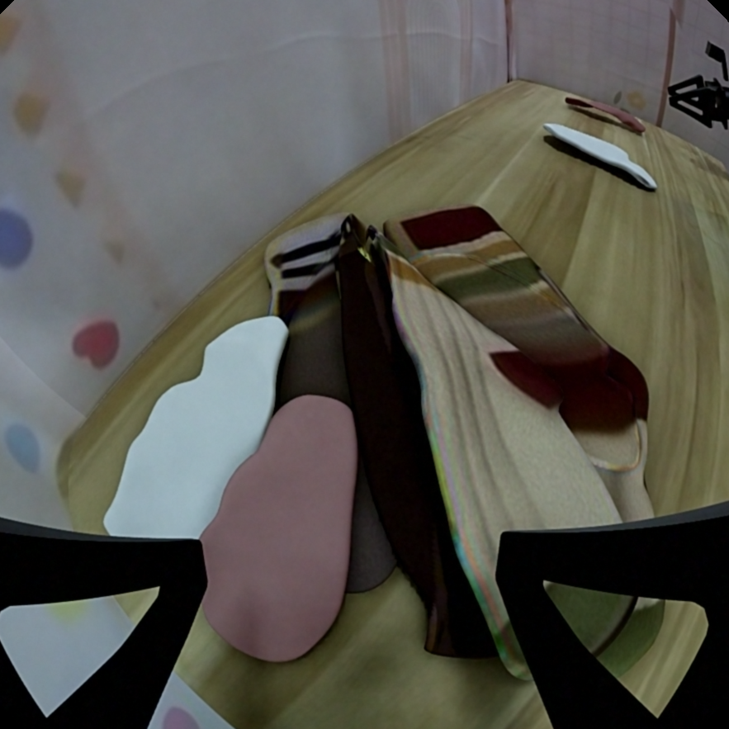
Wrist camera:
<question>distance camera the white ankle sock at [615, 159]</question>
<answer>26.6 cm</answer>
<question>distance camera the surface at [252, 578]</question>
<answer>11.0 cm</answer>
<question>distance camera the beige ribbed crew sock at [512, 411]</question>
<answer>13.4 cm</answer>
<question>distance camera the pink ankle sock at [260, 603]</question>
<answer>10.7 cm</answer>
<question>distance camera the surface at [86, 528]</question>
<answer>14.2 cm</answer>
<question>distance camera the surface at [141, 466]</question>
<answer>14.5 cm</answer>
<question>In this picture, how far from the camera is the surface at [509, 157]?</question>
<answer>29.7 cm</answer>
